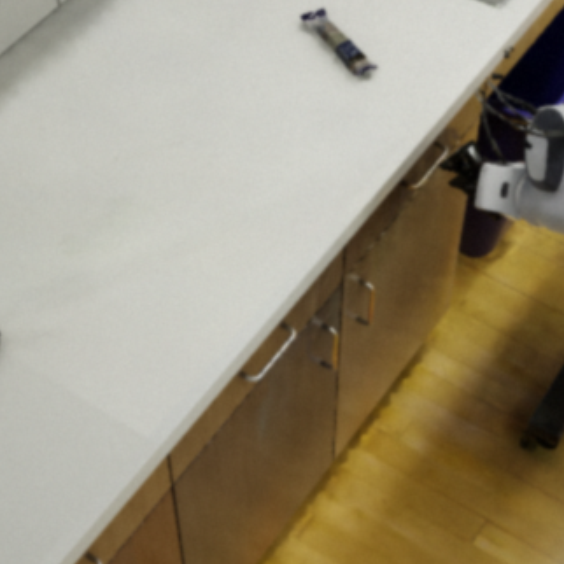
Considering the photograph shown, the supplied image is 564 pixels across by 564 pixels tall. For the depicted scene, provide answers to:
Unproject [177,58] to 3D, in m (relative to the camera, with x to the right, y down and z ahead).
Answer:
(-0.161, -0.345, 2.086)

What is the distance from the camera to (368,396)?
2.505 metres

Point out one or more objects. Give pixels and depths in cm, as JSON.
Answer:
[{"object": "wrapped snack bar", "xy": [359, 63], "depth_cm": 205.3}]

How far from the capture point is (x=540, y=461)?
262.8 centimetres

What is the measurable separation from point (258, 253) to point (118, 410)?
30.8 centimetres

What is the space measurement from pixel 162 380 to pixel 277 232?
28.8cm

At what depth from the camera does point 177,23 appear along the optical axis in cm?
213.5

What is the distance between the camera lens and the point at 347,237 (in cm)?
189.9

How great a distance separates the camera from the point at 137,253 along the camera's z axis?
6.067ft

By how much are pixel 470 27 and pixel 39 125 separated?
0.693 m

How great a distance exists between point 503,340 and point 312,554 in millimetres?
638

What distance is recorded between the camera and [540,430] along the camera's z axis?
2.582m

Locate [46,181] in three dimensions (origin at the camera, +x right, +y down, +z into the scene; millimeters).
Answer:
(-336, -144, 1930)

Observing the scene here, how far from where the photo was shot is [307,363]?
2.103 meters

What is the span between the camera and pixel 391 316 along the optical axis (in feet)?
7.828
